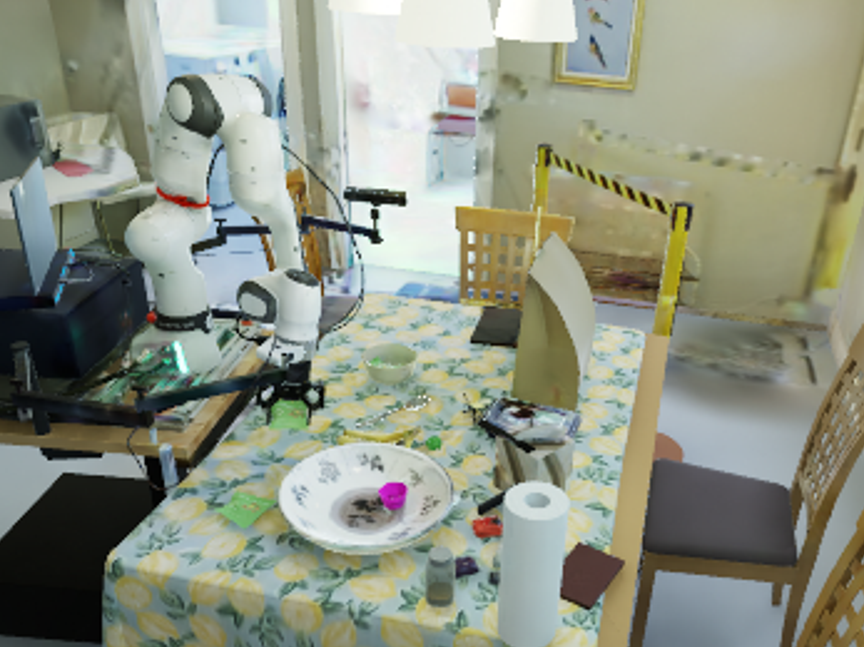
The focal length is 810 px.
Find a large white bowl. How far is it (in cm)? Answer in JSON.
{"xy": [312, 498], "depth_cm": 163.7}
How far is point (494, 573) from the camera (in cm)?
148.4
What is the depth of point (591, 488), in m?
1.76
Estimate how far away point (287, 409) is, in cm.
182.1
